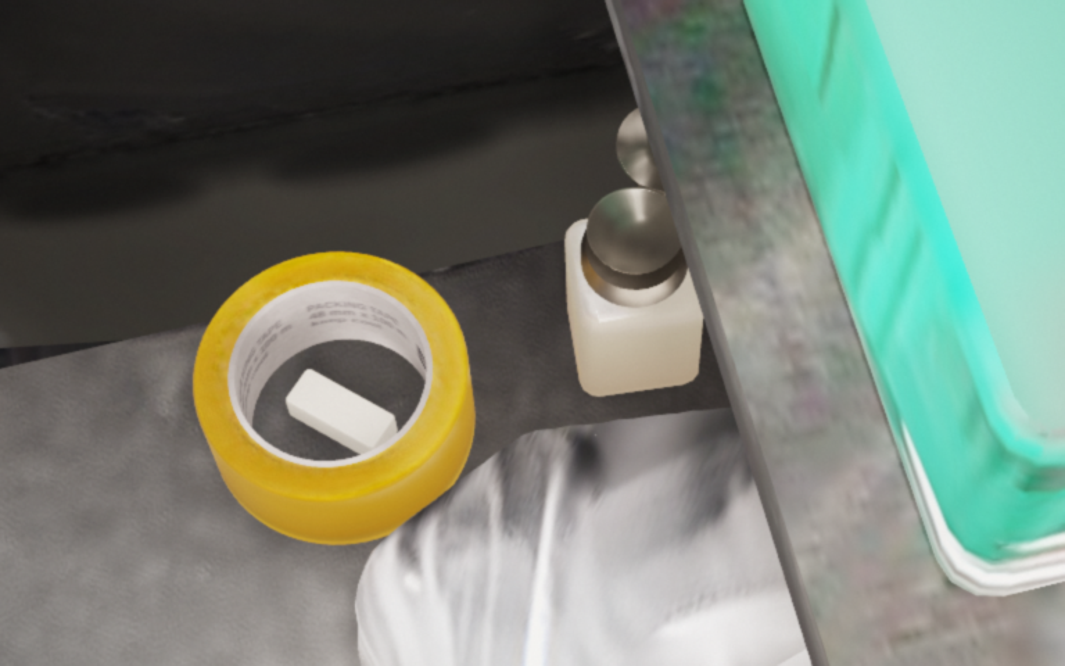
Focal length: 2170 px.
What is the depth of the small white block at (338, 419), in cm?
89.4
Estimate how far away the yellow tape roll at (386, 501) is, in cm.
84.7
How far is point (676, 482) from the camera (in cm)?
78.1
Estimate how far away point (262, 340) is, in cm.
88.4
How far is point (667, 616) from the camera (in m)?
0.753
